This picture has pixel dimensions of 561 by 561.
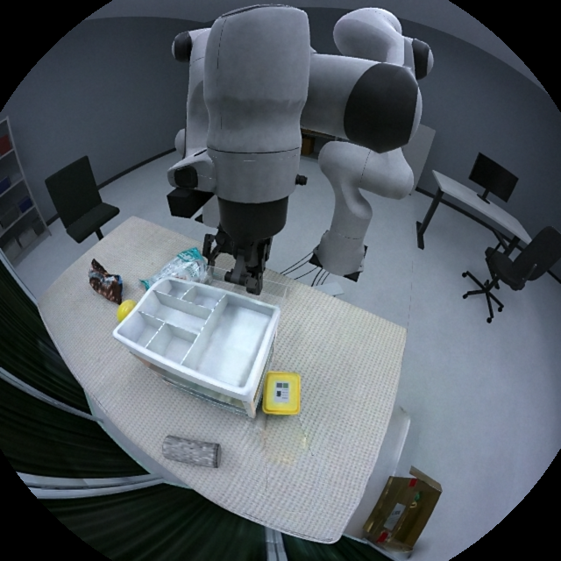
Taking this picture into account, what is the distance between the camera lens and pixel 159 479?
2.147ft

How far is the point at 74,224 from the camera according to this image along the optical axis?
1.23 meters

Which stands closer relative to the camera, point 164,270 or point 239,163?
point 239,163

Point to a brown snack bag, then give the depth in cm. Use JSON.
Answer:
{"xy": [101, 280], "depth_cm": 56.3}

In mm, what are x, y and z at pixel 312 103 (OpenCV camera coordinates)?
(30, -164, 163)

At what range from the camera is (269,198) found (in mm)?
186

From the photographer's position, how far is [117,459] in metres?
0.58

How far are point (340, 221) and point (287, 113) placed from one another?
1.585 ft

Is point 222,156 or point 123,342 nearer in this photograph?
point 222,156

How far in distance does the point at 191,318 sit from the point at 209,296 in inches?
2.03

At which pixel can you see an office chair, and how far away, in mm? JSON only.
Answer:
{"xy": [77, 208], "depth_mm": 1237}

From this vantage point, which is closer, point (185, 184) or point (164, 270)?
point (185, 184)

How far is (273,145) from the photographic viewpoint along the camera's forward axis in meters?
0.15

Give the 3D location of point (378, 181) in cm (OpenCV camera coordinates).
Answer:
(23.0, -23.4, 46.1)

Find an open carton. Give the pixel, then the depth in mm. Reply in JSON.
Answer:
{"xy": [409, 493], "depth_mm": 541}

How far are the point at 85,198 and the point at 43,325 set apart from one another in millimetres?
1102

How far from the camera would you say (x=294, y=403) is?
37.6cm

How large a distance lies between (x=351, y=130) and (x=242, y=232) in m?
0.15

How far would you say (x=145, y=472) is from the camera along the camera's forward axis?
651 mm

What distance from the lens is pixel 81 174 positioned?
114.0cm
